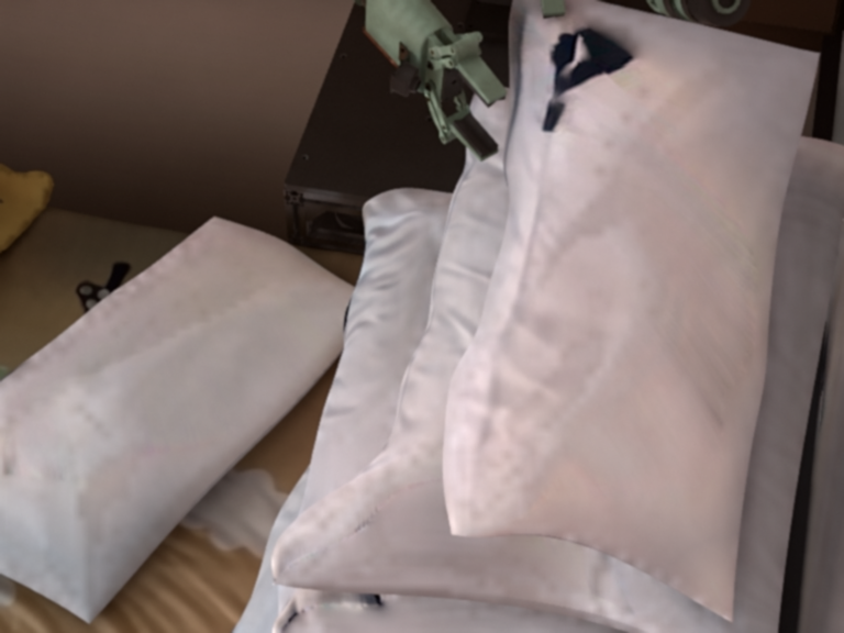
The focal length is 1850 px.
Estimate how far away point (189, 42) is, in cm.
337.2
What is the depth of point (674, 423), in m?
1.61
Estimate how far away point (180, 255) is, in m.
2.50
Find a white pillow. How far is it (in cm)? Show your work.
Position in the image: (620, 112)
Opposite edges: (489, 284), (767, 326)
Apparent span = √((767 - 489)² + (326 - 284)²) = 281 px
Physical span ≈ 26.2 cm
Depth = focal length × physical span / apparent span = 1850 × 26.2 / 281 = 172.5 cm
